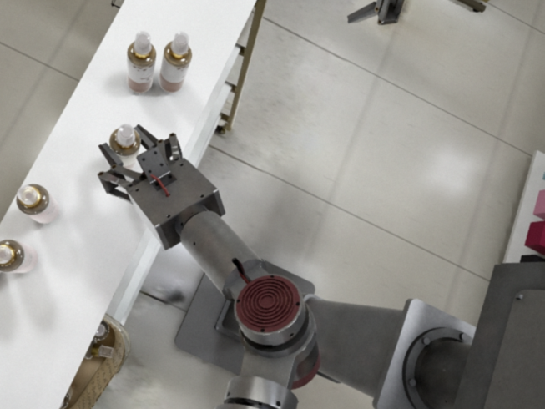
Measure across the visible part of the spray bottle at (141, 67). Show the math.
Actual size ~ 4.0 cm
Opposite edges: (126, 66), (154, 68)
Size in pixels = sqrt((154 - 126)**2 + (68 - 66)**2) = 28 px
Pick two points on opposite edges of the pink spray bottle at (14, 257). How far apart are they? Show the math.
Actual size ~ 4.0 cm
Opposite edges: (11, 272), (18, 242)
Size in pixels = sqrt((18 - 11)**2 + (272 - 242)**2) = 31 px
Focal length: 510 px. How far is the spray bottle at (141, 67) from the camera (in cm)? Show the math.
Distance from the camera = focal length * actual size / size in pixels = 510 * 4.0 / 28 = 72.9 cm
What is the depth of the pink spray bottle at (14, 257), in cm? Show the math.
Distance from the camera = focal length * actual size / size in pixels = 510 * 4.0 / 31 = 65.8 cm
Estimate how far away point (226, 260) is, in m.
0.485
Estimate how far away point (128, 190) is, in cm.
60.2
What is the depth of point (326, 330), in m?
1.019
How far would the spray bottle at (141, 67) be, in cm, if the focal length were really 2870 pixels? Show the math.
Distance from the camera = focal length * actual size / size in pixels = 2870 * 4.0 / 28 = 410.0 cm
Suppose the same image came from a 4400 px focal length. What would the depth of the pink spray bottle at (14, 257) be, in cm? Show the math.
Distance from the camera = focal length * actual size / size in pixels = 4400 * 4.0 / 31 = 567.7 cm
